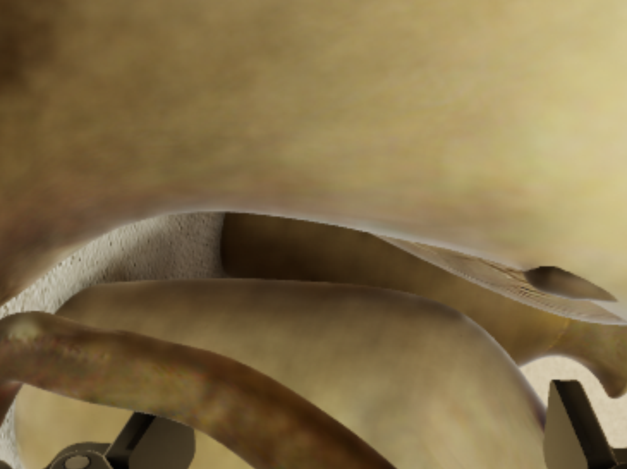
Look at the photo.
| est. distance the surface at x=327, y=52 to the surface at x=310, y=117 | 0.4 in |
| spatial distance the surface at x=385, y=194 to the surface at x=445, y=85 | 0.9 in |
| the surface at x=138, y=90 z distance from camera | 3.9 in |
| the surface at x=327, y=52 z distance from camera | 3.5 in |
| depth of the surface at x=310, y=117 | 3.8 in |
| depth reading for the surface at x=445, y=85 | 3.4 in |
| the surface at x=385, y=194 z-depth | 4.1 in |
